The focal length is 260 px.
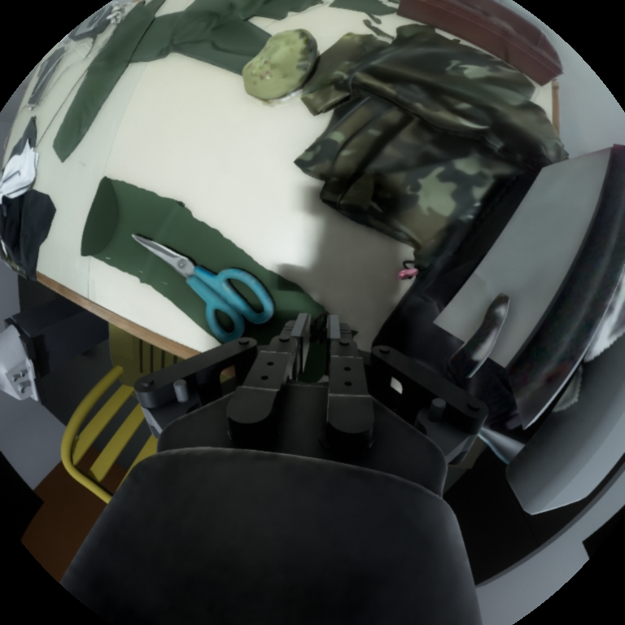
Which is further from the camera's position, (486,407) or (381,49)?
(381,49)

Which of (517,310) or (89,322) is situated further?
(89,322)

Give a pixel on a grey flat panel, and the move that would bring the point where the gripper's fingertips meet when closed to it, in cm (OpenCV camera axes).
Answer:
(565, 187), offset (18.4, -10.5, -5.1)

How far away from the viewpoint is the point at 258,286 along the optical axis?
0.258 metres

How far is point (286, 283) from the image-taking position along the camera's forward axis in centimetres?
26.7

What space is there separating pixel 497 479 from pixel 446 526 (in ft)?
5.735

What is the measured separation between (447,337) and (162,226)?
1.082 feet

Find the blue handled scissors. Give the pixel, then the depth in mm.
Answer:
[226, 297], 264 mm

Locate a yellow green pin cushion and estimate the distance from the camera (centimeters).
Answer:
(268, 81), 18.5 centimeters

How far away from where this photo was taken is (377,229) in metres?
0.243

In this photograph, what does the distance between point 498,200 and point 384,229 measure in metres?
0.138

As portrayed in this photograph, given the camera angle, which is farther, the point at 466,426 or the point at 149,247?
the point at 149,247

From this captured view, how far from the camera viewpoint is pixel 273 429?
65mm

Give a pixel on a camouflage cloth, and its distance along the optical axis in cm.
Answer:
[430, 128], 17.9 cm

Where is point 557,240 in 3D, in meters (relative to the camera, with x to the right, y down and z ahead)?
(0.153, -0.045, 0.103)

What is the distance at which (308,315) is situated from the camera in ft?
0.504

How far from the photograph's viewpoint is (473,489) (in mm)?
1145

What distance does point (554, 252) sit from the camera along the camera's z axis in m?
0.102

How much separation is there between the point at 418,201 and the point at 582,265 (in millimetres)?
165

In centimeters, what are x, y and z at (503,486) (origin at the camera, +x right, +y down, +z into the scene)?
(109.9, 100.1, 93.5)

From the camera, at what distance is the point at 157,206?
25.0 cm
